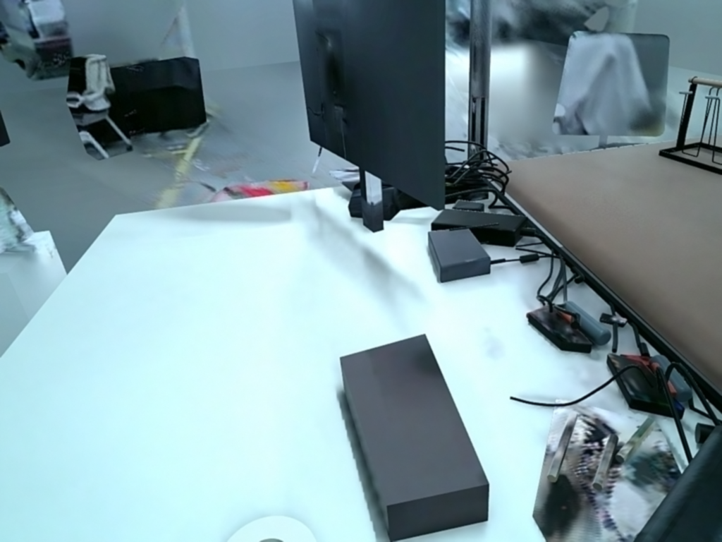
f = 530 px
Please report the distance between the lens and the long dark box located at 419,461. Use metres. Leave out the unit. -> 0.511
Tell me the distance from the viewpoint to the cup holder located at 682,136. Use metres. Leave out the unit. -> 1.341
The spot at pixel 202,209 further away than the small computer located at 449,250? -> yep
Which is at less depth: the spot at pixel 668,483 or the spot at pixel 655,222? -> spot at pixel 668,483
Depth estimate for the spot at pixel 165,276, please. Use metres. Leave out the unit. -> 1.025
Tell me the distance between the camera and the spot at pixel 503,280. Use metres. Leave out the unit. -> 0.895
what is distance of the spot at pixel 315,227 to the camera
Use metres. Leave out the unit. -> 1.169
